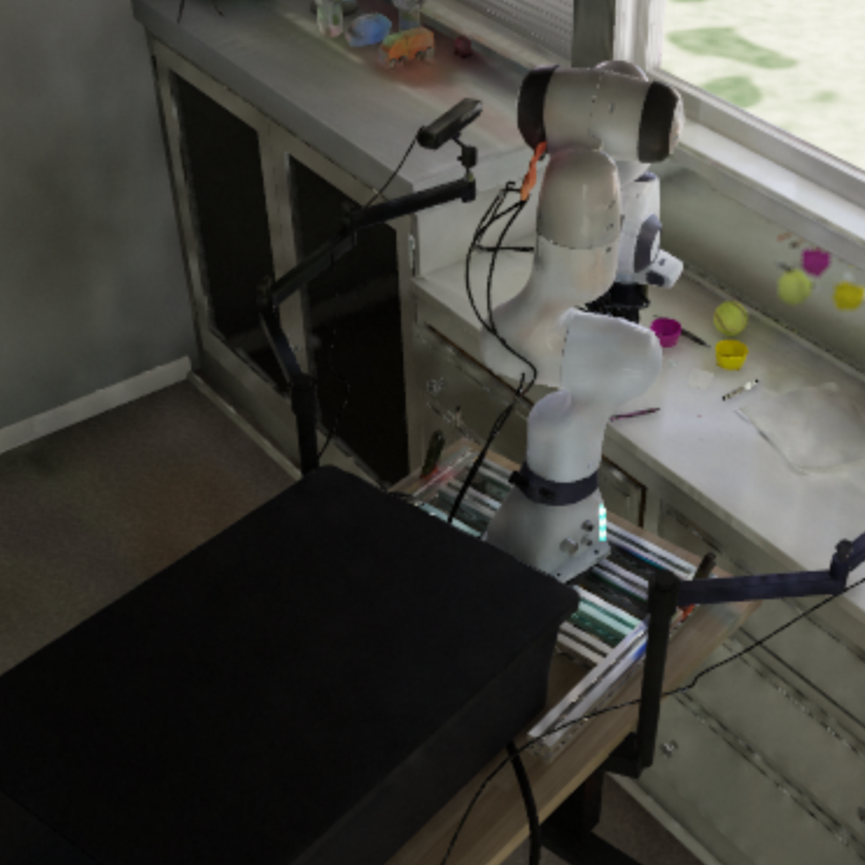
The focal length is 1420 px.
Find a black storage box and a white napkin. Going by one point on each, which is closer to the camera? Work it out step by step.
Black storage box: at (385, 633), depth ≈ 175.9 cm
White napkin: at (819, 441), depth ≈ 238.3 cm
Compare the depths: 175.9 < 238.3
Closer: black storage box
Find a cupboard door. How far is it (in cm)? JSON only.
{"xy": [201, 152], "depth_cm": 336.9}
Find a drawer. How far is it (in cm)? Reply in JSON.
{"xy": [719, 793], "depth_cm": 262.0}
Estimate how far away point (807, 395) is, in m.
2.484
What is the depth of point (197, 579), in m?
1.814
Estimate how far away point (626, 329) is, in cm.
192.8
